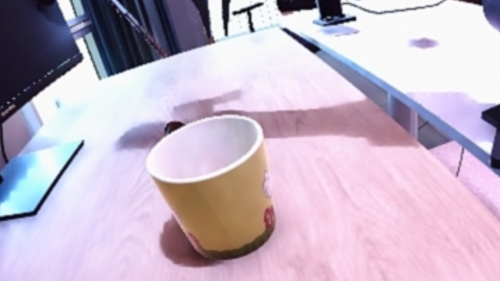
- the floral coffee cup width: 0.071 m
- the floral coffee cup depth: 0.214 m
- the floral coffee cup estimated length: 0.108 m
